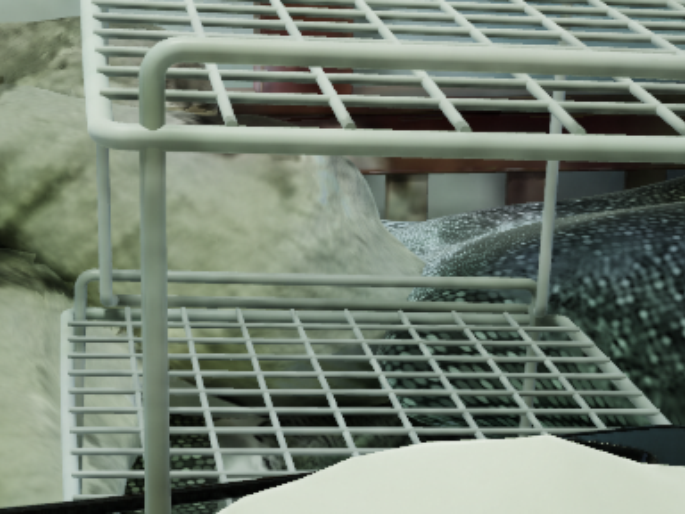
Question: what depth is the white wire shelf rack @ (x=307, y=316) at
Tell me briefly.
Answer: About 106.4 centimetres from the camera.

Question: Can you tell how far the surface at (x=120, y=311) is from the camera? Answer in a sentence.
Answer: The depth is 105.3 centimetres.

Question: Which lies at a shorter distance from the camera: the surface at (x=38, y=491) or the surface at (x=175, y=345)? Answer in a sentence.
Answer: That's the surface at (x=38, y=491).

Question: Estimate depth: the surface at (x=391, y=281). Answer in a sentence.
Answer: It's 106.2 centimetres away.

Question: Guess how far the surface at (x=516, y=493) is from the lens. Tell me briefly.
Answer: About 21.9 centimetres from the camera.

